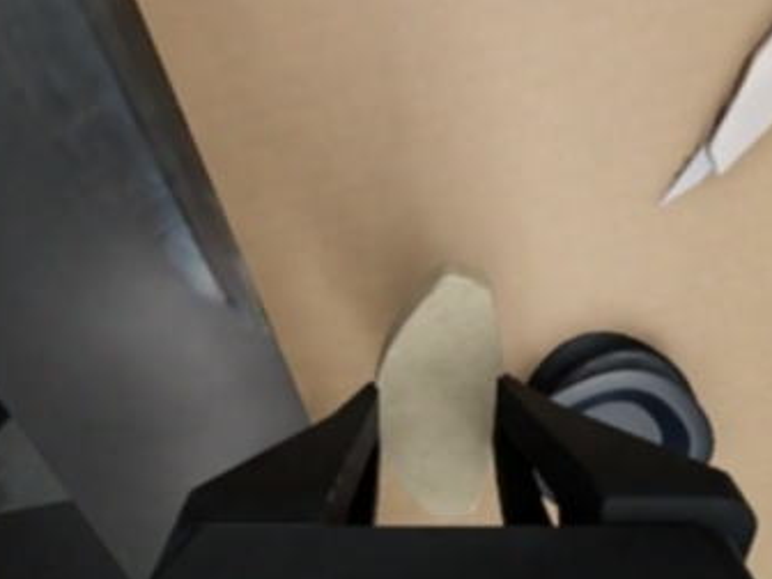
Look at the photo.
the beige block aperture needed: 29mm
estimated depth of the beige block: 150mm
